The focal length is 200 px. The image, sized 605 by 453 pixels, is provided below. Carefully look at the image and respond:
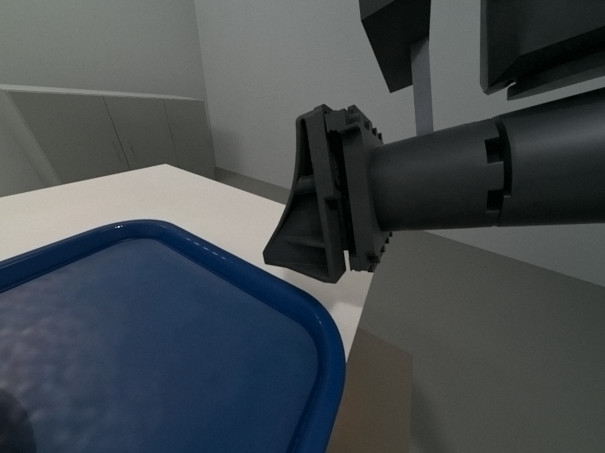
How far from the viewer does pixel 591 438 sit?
2.482ft

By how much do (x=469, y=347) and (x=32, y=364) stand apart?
56.92 inches

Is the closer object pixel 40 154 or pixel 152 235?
pixel 152 235

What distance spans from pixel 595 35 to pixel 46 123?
78.99 inches

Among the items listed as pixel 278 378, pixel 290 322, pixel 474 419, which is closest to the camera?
pixel 278 378

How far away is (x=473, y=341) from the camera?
1037 mm

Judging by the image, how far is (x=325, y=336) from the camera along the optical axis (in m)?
0.152

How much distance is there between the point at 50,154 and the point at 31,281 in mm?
1721

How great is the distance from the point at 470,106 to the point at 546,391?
1680 millimetres

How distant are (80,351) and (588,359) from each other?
1.933 m

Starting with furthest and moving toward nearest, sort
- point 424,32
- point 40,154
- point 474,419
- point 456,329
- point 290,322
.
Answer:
1. point 40,154
2. point 456,329
3. point 474,419
4. point 290,322
5. point 424,32

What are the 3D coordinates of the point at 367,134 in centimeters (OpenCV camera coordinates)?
(3.6, -5.1, 11.0)

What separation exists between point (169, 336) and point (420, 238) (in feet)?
6.703

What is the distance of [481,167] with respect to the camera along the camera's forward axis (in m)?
0.087

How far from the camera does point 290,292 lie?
0.597 ft

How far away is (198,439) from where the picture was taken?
11.2 centimetres

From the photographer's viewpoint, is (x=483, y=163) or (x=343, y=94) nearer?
(x=483, y=163)

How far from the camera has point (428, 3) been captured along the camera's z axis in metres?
0.080

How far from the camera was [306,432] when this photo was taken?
0.356 ft

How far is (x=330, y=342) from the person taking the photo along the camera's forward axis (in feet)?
0.486

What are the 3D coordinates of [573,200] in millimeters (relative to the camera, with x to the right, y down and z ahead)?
(106, -10, 77)

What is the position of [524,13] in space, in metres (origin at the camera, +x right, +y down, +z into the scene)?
(0.081, -0.078, 0.073)

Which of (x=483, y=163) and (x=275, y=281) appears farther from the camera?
(x=275, y=281)
